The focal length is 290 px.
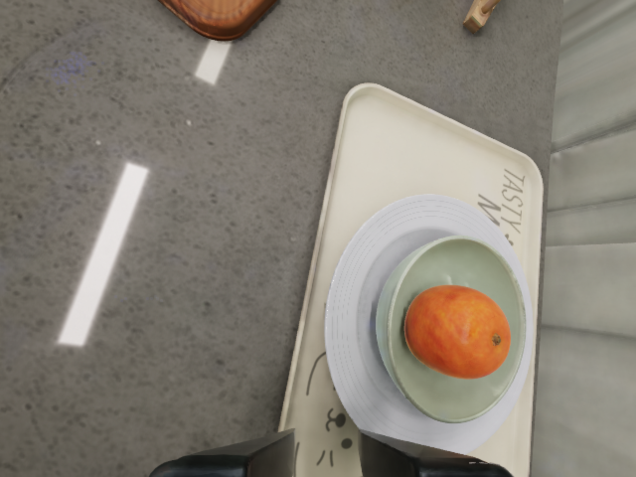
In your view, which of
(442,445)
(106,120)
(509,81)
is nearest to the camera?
(106,120)

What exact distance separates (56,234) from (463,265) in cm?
32.6

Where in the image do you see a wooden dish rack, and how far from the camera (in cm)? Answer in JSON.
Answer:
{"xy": [481, 6], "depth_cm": 34.4}

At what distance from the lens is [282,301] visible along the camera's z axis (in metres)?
0.244

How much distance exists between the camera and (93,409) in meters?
0.192

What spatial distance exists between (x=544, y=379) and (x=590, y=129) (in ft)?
1.059

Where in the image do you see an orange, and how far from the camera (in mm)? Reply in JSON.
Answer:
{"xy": [456, 313], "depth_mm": 210}

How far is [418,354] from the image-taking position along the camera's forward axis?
23.0 centimetres

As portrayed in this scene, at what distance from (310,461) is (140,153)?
0.278 meters

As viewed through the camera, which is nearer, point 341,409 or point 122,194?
point 122,194

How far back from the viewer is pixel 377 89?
0.284m

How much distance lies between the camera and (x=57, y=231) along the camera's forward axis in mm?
196

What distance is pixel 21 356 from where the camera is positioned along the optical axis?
0.183 metres

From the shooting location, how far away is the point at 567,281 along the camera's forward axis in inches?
13.62

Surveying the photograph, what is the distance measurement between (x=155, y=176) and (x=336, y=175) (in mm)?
151

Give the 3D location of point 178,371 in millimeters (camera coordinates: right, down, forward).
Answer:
(-103, 98, 212)

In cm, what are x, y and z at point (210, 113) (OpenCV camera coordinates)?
(-9.0, -10.4, 24.0)

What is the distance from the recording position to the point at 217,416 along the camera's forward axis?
21.7 cm
